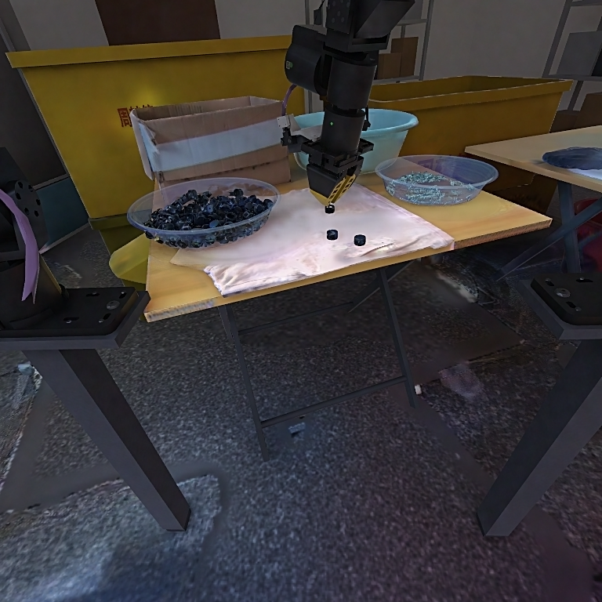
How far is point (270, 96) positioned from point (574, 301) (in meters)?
0.94

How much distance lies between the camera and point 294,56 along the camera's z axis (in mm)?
449

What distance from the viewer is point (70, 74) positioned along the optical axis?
31.30 inches

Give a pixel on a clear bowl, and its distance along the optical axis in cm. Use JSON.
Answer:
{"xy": [410, 193], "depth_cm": 56.8}

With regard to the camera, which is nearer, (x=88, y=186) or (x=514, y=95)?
(x=88, y=186)

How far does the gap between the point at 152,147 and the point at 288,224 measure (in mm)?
282

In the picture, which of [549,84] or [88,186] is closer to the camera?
[88,186]

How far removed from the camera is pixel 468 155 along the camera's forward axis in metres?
1.09

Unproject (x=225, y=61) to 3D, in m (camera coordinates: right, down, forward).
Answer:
(-0.200, -0.632, 0.876)

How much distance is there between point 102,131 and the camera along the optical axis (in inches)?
34.46

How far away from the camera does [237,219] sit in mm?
531

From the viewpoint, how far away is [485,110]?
1026 mm

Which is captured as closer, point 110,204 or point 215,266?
point 215,266

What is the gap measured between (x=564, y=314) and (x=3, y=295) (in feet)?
1.67

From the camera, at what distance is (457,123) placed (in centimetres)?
102.0

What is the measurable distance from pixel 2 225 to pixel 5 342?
11.5cm

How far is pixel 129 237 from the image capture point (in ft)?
3.43

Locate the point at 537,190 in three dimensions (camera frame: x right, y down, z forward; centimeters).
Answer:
(100.8, -47.3, 141.5)
